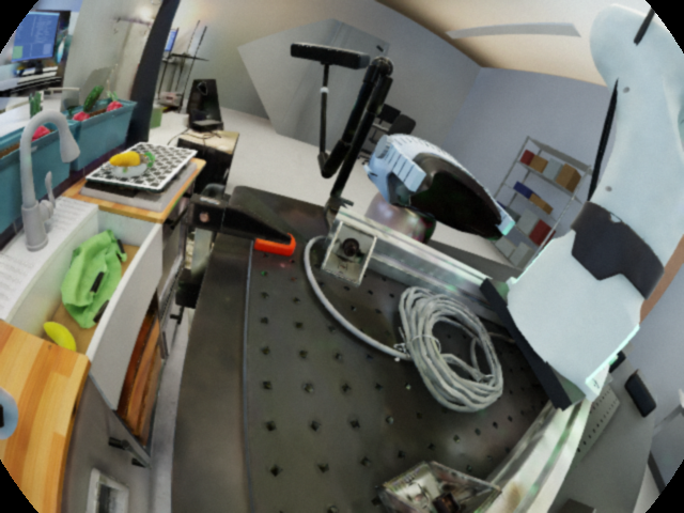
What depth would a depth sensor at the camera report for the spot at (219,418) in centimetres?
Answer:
12.4 cm
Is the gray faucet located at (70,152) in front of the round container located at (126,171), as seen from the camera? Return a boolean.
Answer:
True
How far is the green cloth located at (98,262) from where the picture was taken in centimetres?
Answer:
38.4 cm
